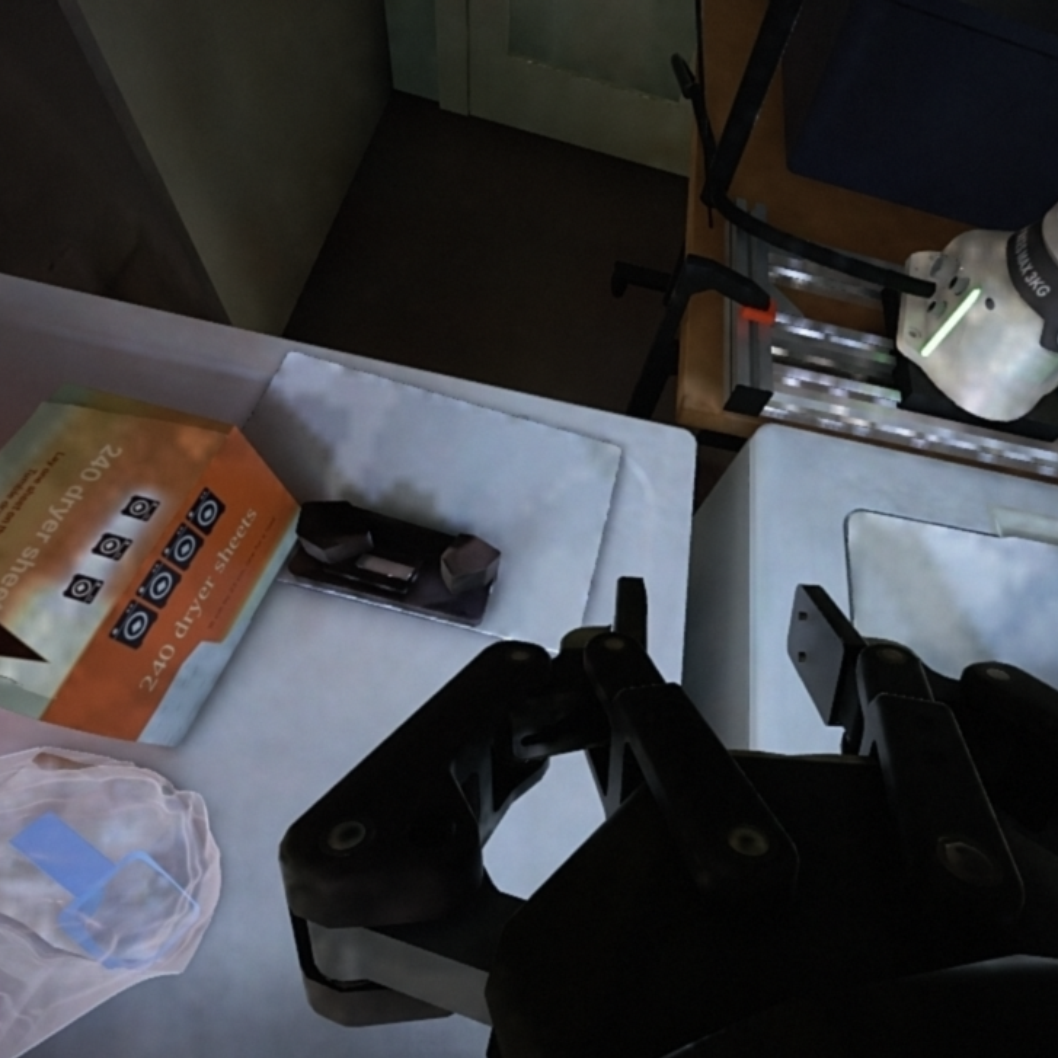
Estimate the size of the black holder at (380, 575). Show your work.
True span ≈ 13.5 cm
Edge pixels: (297, 535), (493, 585)
Apparent span = √((493 − 297)² + (585 − 535)²) = 202 px
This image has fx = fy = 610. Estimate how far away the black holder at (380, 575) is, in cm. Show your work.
Distance = focal length × true span / apparent span = 610 × 13.5 / 202 = 40.8 cm
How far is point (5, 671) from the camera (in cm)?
27.6
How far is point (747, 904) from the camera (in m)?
0.066
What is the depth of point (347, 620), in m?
0.440
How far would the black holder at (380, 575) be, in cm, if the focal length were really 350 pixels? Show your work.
Distance = focal length × true span / apparent span = 350 × 13.5 / 202 = 23.4 cm
